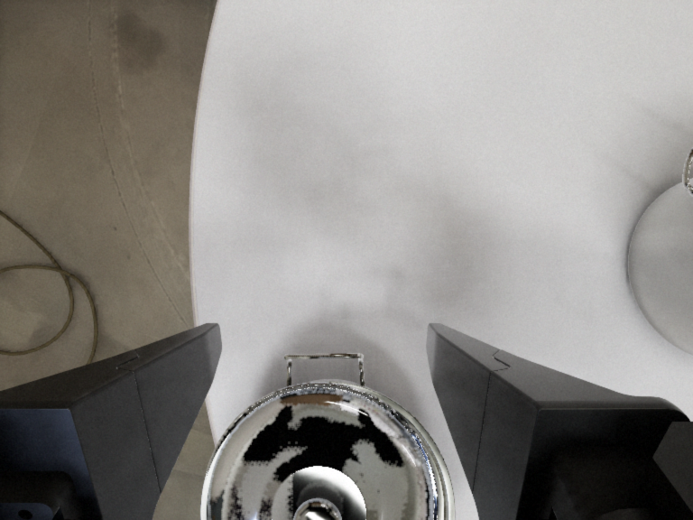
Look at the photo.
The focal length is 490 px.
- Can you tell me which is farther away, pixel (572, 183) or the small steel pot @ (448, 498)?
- Pixel (572, 183)
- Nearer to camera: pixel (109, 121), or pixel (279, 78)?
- Pixel (279, 78)
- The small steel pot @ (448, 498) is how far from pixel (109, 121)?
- 101.2 centimeters
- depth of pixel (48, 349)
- 95.3 centimeters
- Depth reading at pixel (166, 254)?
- 96.3 centimeters
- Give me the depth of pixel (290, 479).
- 18.4 centimeters
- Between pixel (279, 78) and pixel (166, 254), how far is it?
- 79.4 centimeters
